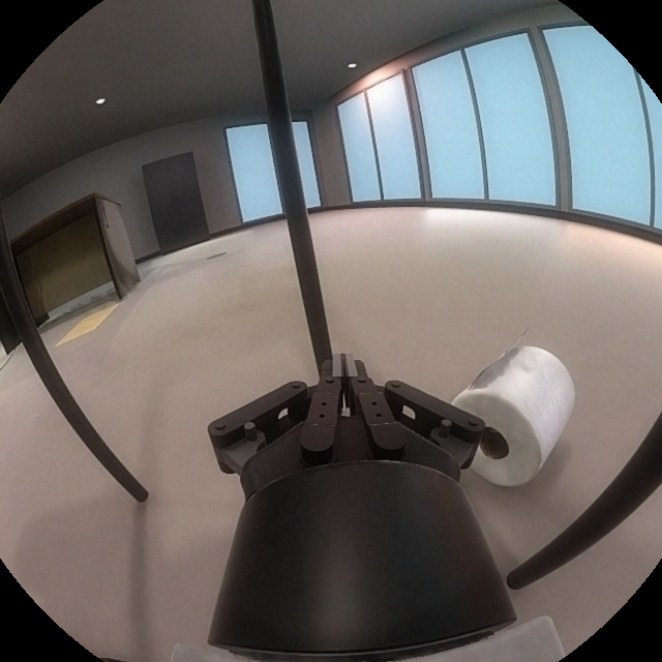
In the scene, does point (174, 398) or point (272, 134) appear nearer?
point (272, 134)

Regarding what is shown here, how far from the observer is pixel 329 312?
690 mm

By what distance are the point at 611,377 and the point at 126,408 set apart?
35.59 inches

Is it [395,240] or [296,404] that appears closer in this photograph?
[296,404]

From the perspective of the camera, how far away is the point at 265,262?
1448mm

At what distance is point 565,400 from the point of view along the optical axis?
0.196 m

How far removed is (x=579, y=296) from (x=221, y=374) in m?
0.936

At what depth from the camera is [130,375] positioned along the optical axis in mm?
552

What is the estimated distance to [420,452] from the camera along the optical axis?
0.314 feet

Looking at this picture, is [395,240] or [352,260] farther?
[395,240]

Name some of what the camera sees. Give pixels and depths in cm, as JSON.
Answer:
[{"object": "toilet paper roll", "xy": [509, 397], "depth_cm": 19.3}]

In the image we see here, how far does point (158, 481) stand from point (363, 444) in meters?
0.345

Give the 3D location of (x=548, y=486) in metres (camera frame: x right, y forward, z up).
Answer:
(0.234, 0.198, -0.167)

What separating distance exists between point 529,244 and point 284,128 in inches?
55.93

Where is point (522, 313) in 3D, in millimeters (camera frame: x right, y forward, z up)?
(441, 530, 39)

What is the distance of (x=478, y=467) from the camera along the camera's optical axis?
0.243 meters

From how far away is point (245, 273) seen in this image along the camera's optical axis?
4.200 ft

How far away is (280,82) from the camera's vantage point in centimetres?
18.7
